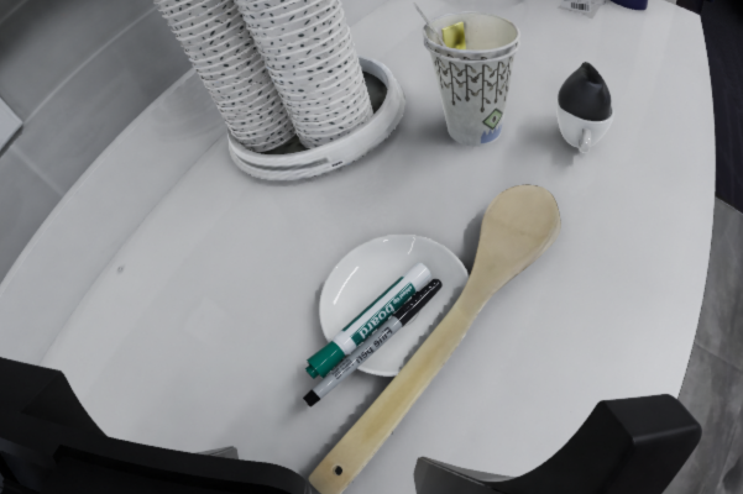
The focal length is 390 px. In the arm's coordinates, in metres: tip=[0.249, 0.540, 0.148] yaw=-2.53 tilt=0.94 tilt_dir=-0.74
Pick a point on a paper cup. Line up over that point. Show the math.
Paper cup: at (490, 64)
Going straight down, the gripper lands at: (378, 469)
Offset right in the image ≈ 0.116 m
Offset up in the image ≈ 0.295 m
Image right, in the arm's axes = (cos(yaw), sin(yaw)) = (cos(-2.53), sin(-2.53)) = (-0.819, -0.574)
Image up, in the arm's axes = (-sin(yaw), cos(yaw)) = (0.574, -0.819)
Move = offset right * image right + offset up * image up = 0.116 * (-0.819, -0.574) + 0.295 * (0.574, -0.819) = (0.074, -0.308) m
Target = tip + move = (0.249, 0.540) + (0.074, -0.308) = (0.323, 0.232) m
Distance to move = sqrt(0.074^2 + (-0.308)^2) = 0.317 m
Already lined up (within 0.02 m)? 0.317 >= 0.02, so no
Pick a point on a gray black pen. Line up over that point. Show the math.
Gray black pen: at (365, 351)
Going straight down, the gripper lands at: (378, 469)
Offset right in the image ≈ -0.006 m
Offset up in the image ≈ 0.081 m
Image right, in the arm's axes = (cos(yaw), sin(yaw)) = (cos(-2.53), sin(-2.53)) = (-0.819, -0.574)
Image up, in the arm's axes = (-sin(yaw), cos(yaw)) = (0.574, -0.819)
Move = offset right * image right + offset up * image up = -0.006 * (-0.819, -0.574) + 0.081 * (0.574, -0.819) = (0.051, -0.063) m
Target = tip + move = (0.249, 0.540) + (0.051, -0.063) = (0.300, 0.477) m
Distance to move = sqrt(0.051^2 + (-0.063)^2) = 0.081 m
Already lined up (within 0.02 m)? 0.081 >= 0.02, so no
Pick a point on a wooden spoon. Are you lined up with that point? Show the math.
Wooden spoon: at (537, 216)
Going straight down, the gripper lands at: (378, 469)
Offset right in the image ≈ 0.137 m
Offset up in the image ≈ 0.186 m
Image right, in the arm's axes = (cos(yaw), sin(yaw)) = (cos(-2.53), sin(-2.53)) = (-0.819, -0.574)
Image up, in the arm's axes = (-sin(yaw), cos(yaw)) = (0.574, -0.819)
Move = offset right * image right + offset up * image up = 0.137 * (-0.819, -0.574) + 0.186 * (0.574, -0.819) = (-0.005, -0.231) m
Target = tip + move = (0.249, 0.540) + (-0.005, -0.231) = (0.244, 0.309) m
Distance to move = sqrt((-0.005)^2 + (-0.231)^2) = 0.231 m
Lined up (within 0.02 m)? 0.231 >= 0.02, so no
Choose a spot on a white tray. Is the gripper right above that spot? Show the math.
White tray: at (294, 167)
Going straight down, the gripper lands at: (378, 469)
Offset right in the image ≈ -0.087 m
Offset up in the image ≈ 0.289 m
Image right, in the arm's axes = (cos(yaw), sin(yaw)) = (cos(-2.53), sin(-2.53)) = (-0.819, -0.574)
Image up, in the arm's axes = (-sin(yaw), cos(yaw)) = (0.574, -0.819)
Move = offset right * image right + offset up * image up = -0.087 * (-0.819, -0.574) + 0.289 * (0.574, -0.819) = (0.237, -0.187) m
Target = tip + move = (0.249, 0.540) + (0.237, -0.187) = (0.486, 0.353) m
Distance to move = sqrt(0.237^2 + (-0.187)^2) = 0.302 m
Lined up (within 0.02 m)? 0.302 >= 0.02, so no
